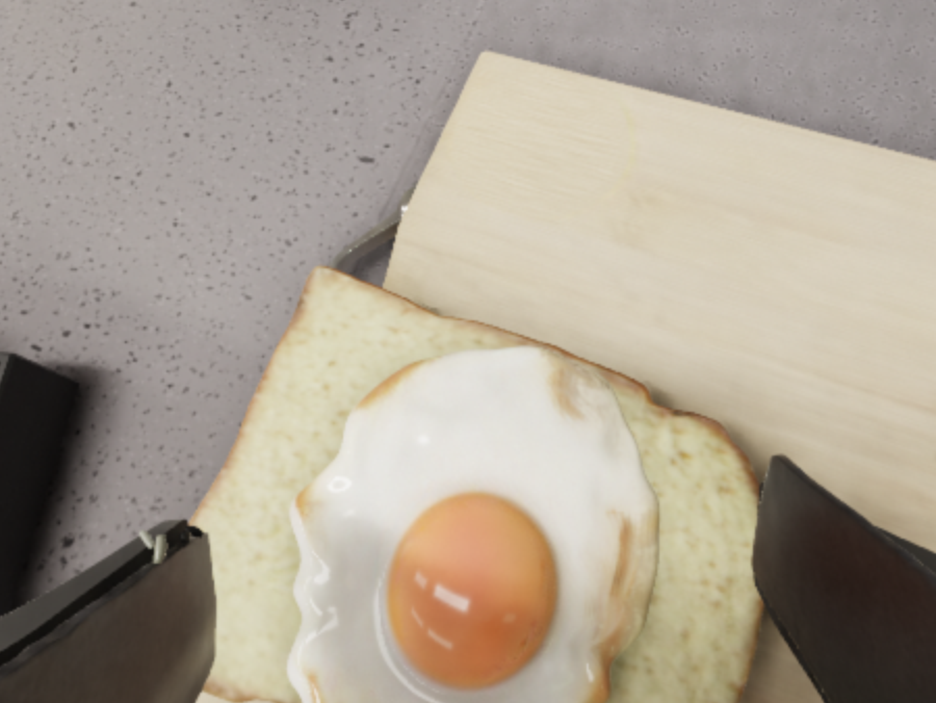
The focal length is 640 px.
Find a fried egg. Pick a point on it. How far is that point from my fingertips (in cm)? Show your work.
Where the fingertips would meet: pixel (480, 547), depth ≈ 11.9 cm
Fried egg: pixel (496, 629), depth ≈ 13.4 cm
Ahead = object depth - fingertip depth = 13.4 - 11.9 = 1.5 cm
Right of the fingertips ≈ 0.3 cm
Down from the fingertips ≈ 2.2 cm
Total distance = √(ahead² + right² + down²) = √(1.5² + 0.3² + 2.2²) = 2.7 cm
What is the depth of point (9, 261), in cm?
23.6
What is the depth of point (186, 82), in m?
0.26
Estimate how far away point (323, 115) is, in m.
0.25
